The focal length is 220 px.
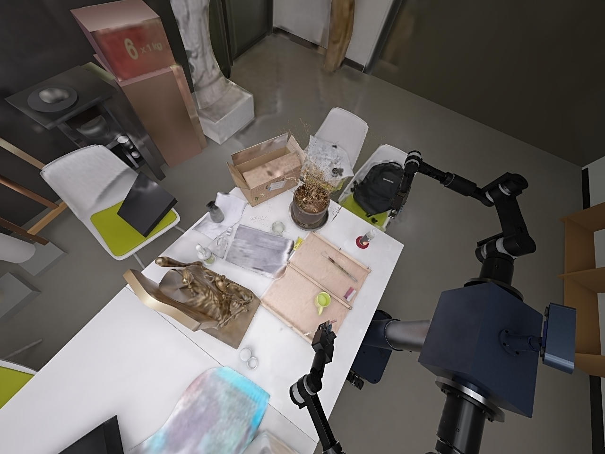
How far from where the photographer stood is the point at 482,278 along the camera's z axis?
0.781m

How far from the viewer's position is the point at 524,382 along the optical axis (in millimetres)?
601

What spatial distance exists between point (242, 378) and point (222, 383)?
9.5 cm

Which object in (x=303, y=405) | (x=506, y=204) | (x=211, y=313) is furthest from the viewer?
(x=211, y=313)

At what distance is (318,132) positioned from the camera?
206.9 cm

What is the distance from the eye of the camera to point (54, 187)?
53.16 inches

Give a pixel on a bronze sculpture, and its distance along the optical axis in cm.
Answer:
[207, 294], 102.3 cm

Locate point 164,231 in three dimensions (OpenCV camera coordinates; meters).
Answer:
(-1.028, 0.033, 1.621)

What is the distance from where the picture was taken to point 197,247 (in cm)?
108.4

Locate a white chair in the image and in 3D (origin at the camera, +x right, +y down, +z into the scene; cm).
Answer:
[94,191], at (-146.3, -25.1, 153.3)

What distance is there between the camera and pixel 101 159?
4.806ft

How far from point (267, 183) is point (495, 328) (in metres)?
1.193

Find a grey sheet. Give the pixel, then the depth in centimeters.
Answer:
[266,248], 135.5 centimeters

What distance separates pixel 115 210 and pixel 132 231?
0.226m

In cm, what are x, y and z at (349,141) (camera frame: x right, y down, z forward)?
(43.9, -80.1, 203.6)

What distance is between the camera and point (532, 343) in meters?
0.570

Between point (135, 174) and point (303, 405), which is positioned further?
point (135, 174)

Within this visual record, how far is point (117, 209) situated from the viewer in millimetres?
1622

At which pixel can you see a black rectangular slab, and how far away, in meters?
(140, 198), 1.554 meters

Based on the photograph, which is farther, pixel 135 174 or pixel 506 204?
pixel 135 174

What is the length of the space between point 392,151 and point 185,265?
5.720ft

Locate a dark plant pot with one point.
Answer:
(308, 213)
